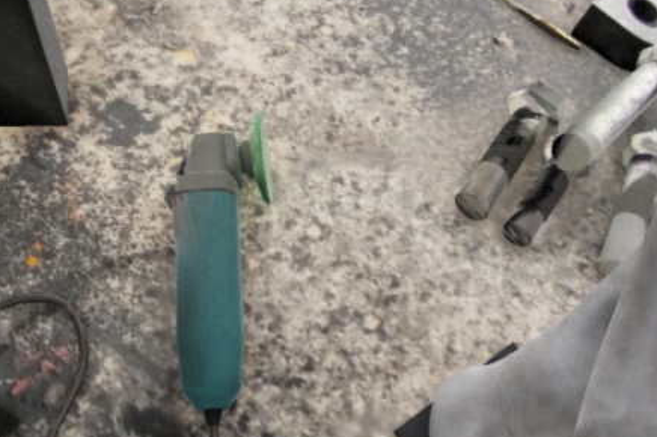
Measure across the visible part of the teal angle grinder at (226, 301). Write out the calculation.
Real size ≈ 27.5 cm
Edge pixels: (213, 132), (234, 399)
Apparent size = √((234 − 213)² + (399 − 132)²) = 268 px
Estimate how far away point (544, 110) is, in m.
0.772
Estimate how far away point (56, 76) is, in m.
0.611
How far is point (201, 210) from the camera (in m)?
0.588
